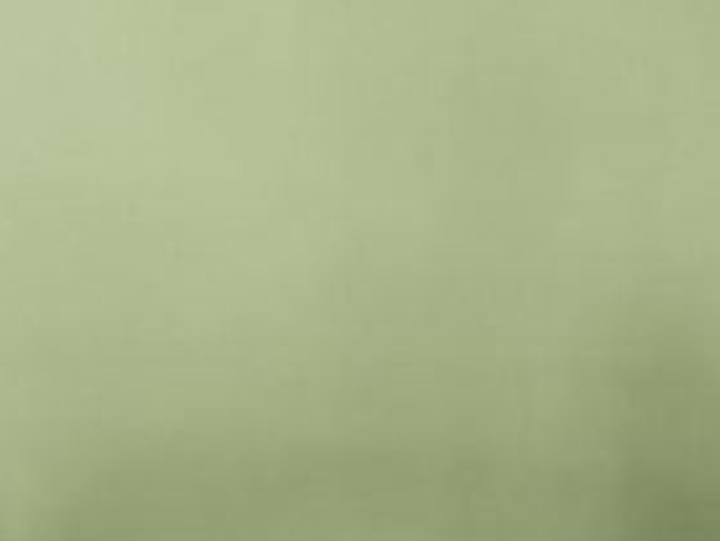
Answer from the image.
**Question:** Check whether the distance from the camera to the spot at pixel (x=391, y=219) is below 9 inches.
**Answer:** Yes.

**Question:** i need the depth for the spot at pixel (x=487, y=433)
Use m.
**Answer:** It's 0.113 meters away.

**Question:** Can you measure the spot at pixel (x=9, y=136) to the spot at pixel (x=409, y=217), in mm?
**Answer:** Best guess: 27 millimeters.

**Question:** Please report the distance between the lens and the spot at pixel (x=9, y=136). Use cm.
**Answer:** The camera is 9.9 centimeters from the spot at pixel (x=9, y=136).

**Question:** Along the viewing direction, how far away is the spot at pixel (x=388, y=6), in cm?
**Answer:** It's roughly 9.4 centimeters from the lens.

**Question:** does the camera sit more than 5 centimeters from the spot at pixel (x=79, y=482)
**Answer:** Yes.

